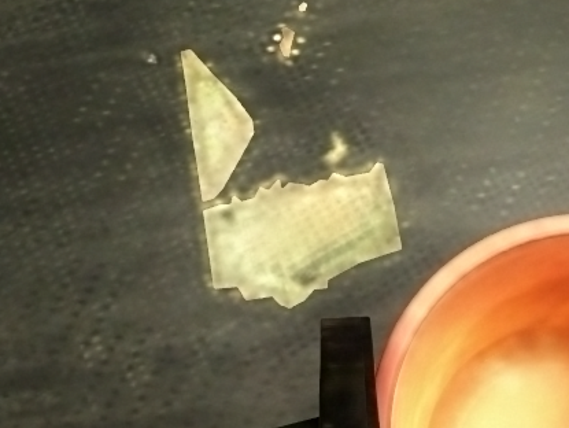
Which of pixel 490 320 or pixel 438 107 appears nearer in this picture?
pixel 490 320

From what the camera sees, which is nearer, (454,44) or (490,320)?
(490,320)

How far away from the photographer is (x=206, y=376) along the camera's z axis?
300mm

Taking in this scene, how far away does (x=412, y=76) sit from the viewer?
0.319 metres

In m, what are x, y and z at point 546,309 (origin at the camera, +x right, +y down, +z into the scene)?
(0.040, 0.014, 0.183)

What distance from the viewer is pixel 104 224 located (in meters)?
0.311

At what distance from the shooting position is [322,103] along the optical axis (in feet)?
1.041

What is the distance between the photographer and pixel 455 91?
31.7 centimetres

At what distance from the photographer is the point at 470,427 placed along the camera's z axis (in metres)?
0.190

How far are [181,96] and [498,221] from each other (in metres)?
0.088

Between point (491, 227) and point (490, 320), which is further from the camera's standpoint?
point (491, 227)

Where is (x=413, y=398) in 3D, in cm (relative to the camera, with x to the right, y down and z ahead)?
(1.8, 2.6, 17.0)

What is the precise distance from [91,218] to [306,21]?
76 millimetres

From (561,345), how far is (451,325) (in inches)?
1.18

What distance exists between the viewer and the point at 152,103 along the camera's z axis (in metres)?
0.319

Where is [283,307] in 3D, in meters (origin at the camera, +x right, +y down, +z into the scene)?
(0.000, 0.023, 0.304)

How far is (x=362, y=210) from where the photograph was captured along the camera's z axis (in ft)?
1.016

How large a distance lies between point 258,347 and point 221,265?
0.023 m

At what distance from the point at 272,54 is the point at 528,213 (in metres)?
0.079

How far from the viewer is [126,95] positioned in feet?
1.048
